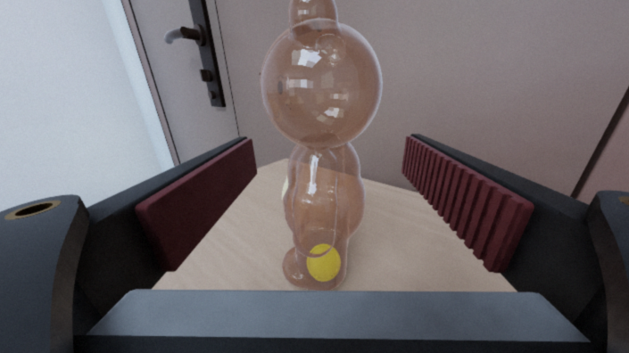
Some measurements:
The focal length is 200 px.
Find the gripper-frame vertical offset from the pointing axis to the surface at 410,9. up: 4.9 inches
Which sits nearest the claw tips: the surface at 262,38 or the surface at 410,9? the surface at 410,9
